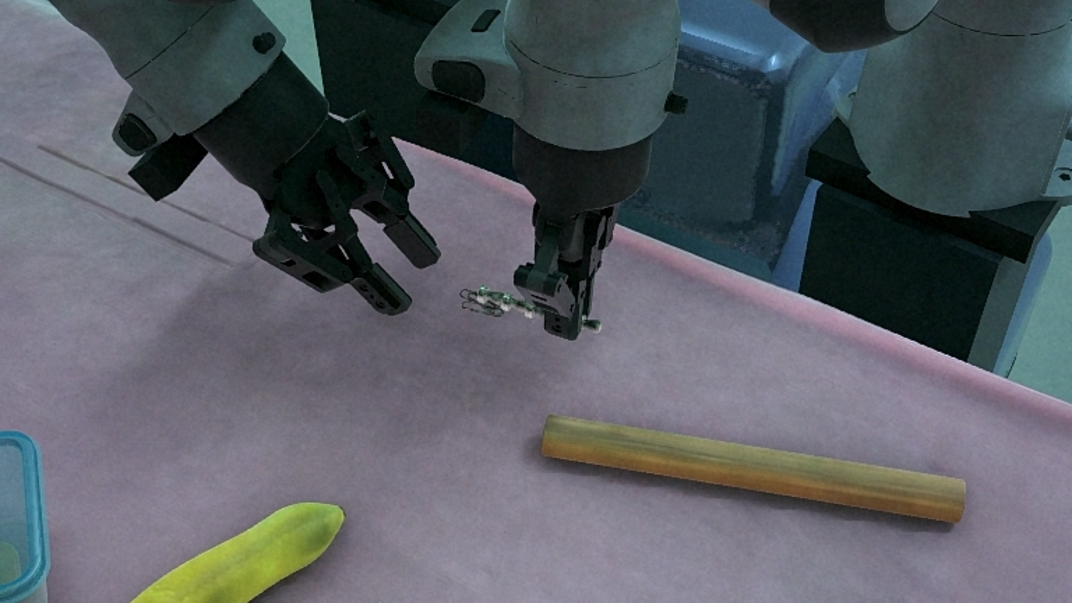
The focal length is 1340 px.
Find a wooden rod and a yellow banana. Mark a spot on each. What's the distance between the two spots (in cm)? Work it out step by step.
Wooden rod: pixel (945, 503), depth ≈ 76.7 cm
Yellow banana: pixel (254, 552), depth ≈ 73.3 cm
Gap across the image ≈ 38.8 cm
Depth gap = 76.7 - 73.3 = 3.4 cm
Distance = sqrt(gap across the image^2 + depth gap^2) = sqrt(38.8^2 + 3.4^2) = 38.9 cm
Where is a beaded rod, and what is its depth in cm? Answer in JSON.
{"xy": [517, 304], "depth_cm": 83.5}
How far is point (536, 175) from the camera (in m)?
0.71
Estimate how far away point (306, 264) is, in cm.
81.1
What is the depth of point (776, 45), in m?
1.07
